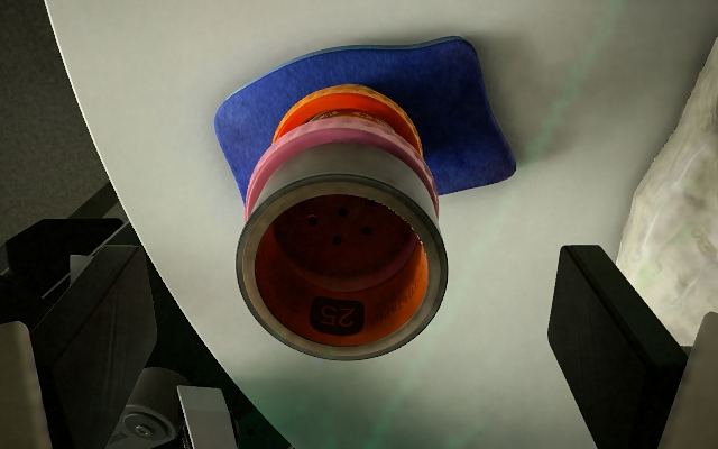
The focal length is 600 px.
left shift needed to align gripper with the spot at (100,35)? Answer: Yes.
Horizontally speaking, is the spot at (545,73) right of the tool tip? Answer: Yes.
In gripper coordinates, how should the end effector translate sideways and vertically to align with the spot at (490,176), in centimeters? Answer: 5.6 cm to the right, 2.4 cm down.
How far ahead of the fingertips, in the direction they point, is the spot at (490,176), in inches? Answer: 5.0 in.
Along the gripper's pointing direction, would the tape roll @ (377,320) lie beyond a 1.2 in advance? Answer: No.
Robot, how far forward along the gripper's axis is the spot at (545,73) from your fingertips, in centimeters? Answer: 14.2 cm.
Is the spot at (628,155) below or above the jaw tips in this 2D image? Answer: Above.
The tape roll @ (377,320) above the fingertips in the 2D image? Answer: No.
